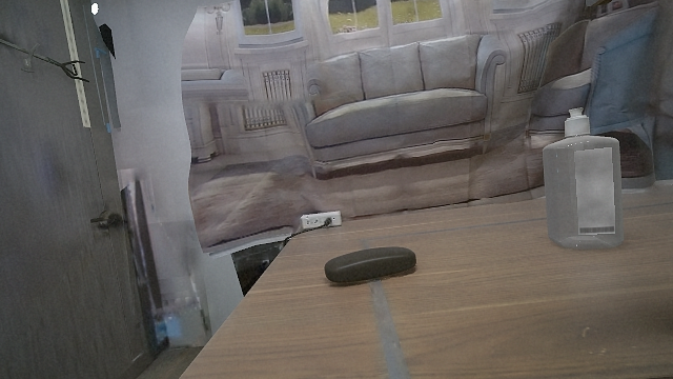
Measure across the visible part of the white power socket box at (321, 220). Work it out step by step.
True span ≈ 14.1 cm
Edge pixels: (299, 223), (340, 218)
Span in the image = √((340 − 299)² + (223 − 218)²) = 41 px
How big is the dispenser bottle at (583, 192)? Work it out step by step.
True span ≈ 19.6 cm
Edge pixels: (580, 135), (586, 249)
Span in the image = √((586 − 580)² + (249 − 135)²) = 114 px
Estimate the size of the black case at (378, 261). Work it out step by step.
True span ≈ 15.7 cm
Edge pixels: (324, 272), (415, 254)
Span in the image = √((415 − 324)² + (272 − 254)²) = 93 px
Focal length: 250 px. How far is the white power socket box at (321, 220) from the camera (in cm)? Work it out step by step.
Depth = focal length × true span ÷ span in the image = 250 × 14.1 ÷ 41 = 86.0 cm
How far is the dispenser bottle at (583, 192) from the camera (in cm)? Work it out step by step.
Depth = focal length × true span ÷ span in the image = 250 × 19.6 ÷ 114 = 43.0 cm
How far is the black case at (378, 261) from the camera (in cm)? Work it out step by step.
Depth = focal length × true span ÷ span in the image = 250 × 15.7 ÷ 93 = 42.2 cm
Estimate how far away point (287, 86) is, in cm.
84.2
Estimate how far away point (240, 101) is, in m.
0.816
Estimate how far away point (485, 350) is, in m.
0.237
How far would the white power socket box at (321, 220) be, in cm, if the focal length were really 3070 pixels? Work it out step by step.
Depth = focal length × true span ÷ span in the image = 3070 × 14.1 ÷ 41 = 1055.8 cm
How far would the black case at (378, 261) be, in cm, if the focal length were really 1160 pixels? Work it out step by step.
Depth = focal length × true span ÷ span in the image = 1160 × 15.7 ÷ 93 = 195.8 cm
